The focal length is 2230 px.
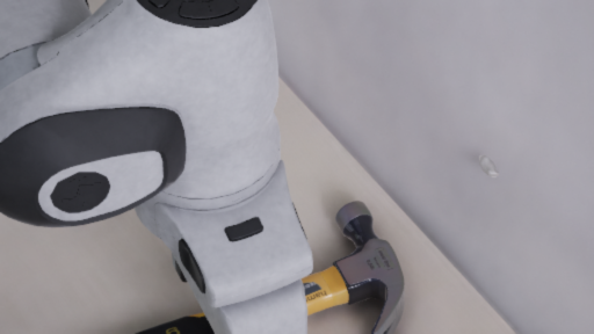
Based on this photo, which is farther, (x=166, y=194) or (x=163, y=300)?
(x=163, y=300)

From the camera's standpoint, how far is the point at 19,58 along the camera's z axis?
3.888 feet

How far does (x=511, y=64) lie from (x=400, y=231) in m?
0.242

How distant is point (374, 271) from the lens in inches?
56.13

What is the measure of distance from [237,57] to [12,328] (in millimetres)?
336

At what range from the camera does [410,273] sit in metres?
1.453

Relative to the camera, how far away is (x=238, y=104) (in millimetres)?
1200

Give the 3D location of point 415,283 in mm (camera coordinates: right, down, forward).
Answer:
(77, 76, 1448)

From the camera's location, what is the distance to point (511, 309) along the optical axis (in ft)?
4.637

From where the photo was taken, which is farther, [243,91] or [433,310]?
[433,310]

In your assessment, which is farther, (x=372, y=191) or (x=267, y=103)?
(x=372, y=191)

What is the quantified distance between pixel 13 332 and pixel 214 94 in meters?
0.313

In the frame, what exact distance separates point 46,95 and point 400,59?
0.972ft

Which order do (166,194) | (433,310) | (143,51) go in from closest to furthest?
1. (143,51)
2. (166,194)
3. (433,310)

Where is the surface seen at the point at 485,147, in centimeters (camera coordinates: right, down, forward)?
(11.3, -1.2, 134.0)

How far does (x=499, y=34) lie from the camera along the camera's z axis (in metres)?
1.259

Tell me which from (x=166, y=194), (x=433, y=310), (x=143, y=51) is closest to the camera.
(x=143, y=51)

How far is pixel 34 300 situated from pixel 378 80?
26.5 centimetres

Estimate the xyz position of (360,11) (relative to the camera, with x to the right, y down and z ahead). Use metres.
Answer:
(0.040, -0.099, 1.406)

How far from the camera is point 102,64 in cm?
116.8

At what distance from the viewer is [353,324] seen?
1.427m

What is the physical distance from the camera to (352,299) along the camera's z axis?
1.429 m

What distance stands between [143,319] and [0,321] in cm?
9.2
